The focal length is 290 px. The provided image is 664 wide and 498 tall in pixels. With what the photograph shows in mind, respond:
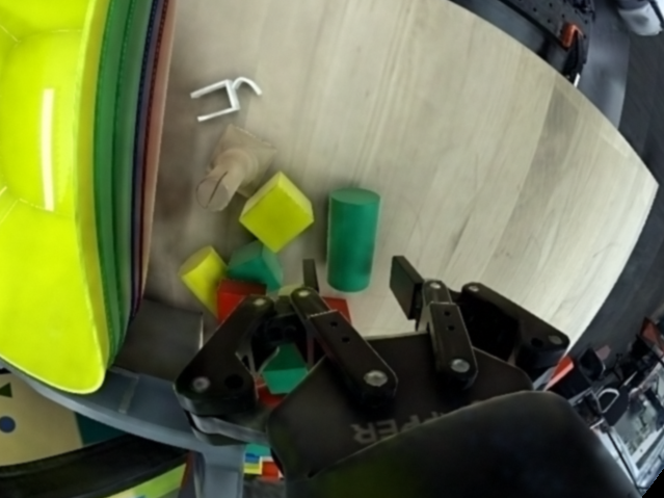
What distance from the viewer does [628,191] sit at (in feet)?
0.706

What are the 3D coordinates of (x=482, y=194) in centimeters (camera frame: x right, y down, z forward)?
(11.3, -3.9, 19.3)

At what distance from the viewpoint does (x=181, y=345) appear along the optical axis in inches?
6.68

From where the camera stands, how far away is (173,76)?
129 millimetres

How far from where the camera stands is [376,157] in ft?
0.561

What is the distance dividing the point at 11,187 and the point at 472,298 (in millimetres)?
279

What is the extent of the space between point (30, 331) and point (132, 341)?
7.4cm

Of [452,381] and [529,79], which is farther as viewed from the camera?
[529,79]

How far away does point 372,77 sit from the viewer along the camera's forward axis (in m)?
0.146

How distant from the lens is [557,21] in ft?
0.632

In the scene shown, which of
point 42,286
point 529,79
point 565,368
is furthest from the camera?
point 565,368

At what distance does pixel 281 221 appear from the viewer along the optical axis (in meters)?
0.153

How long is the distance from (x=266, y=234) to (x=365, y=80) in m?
0.105

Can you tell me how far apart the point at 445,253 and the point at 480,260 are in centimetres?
3.9

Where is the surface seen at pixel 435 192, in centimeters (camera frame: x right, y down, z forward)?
(7.2, -3.8, 18.8)

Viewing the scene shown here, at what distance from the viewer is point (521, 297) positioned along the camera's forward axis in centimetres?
25.8

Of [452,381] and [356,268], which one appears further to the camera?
[356,268]

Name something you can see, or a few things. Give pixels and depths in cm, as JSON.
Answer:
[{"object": "green cylinder block", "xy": [348, 238], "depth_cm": 16.3}, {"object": "beige peg", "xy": [235, 156], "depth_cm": 13.4}, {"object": "yellow cube", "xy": [267, 207], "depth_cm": 14.8}, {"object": "green bowl", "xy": [103, 123], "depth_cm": 4.6}, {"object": "red bowl", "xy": [160, 78], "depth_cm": 6.9}, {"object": "blue bowl", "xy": [136, 213], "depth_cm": 7.9}]
